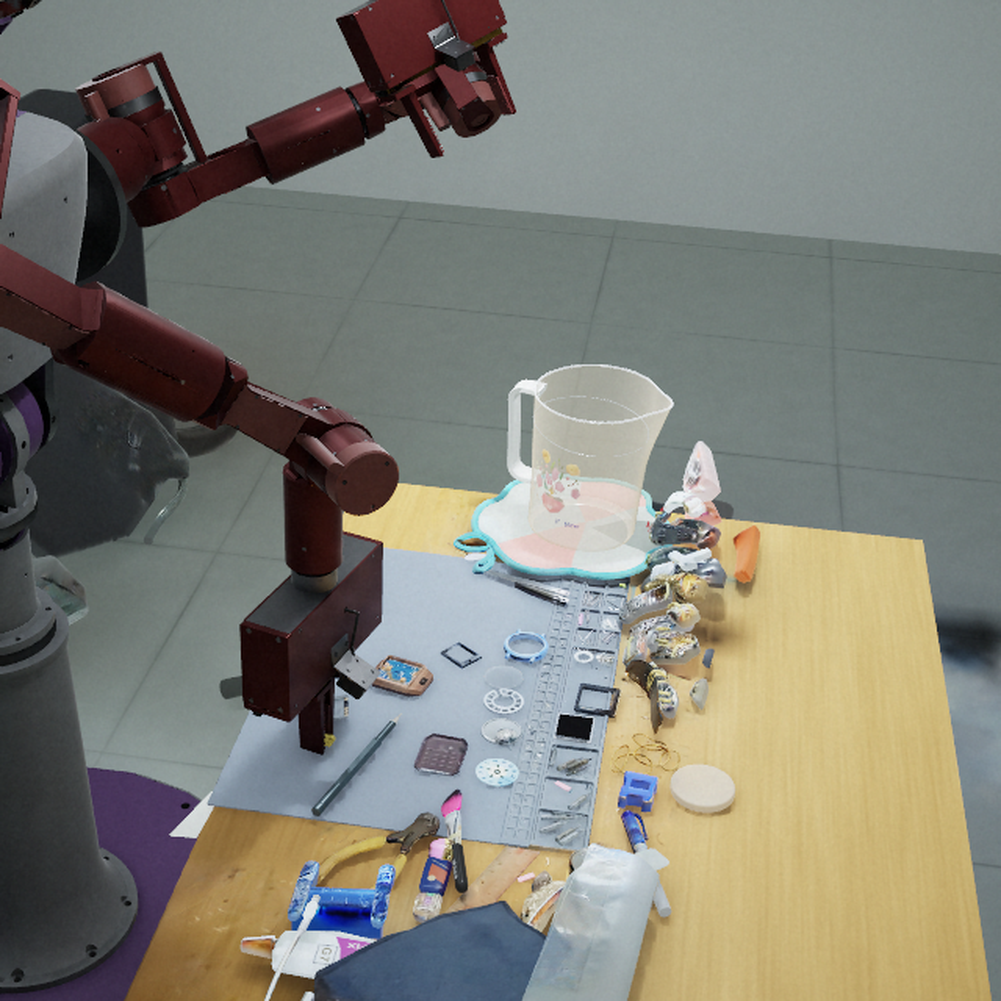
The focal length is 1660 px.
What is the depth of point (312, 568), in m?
1.321
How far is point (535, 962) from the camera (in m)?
1.198
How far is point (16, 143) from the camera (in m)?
1.564
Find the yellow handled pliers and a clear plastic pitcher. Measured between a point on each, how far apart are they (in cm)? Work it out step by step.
Yellow handled pliers: pixel (423, 820), depth ≈ 134.8 cm
Clear plastic pitcher: pixel (584, 423), depth ≈ 162.9 cm
Offset in the image plane ≈ 36.6 cm
Depth offset = 162.9 - 134.8 = 28.1 cm
Distance = sqrt(offset in the image plane^2 + depth offset^2) = sqrt(36.6^2 + 28.1^2) = 46.1 cm
